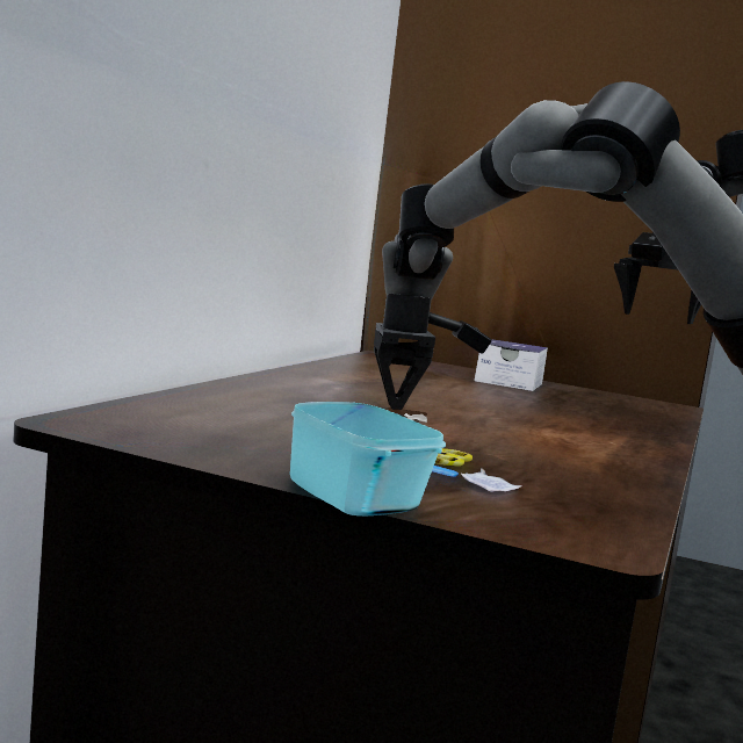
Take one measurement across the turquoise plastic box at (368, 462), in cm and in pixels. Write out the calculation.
True size ≈ 12.8 cm
Endpoints: (292, 432), (426, 485)
Apparent size = √((426 − 292)² + (485 − 432)²) = 144 px
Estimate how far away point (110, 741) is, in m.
0.886
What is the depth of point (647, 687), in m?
1.566
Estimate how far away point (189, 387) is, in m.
1.130
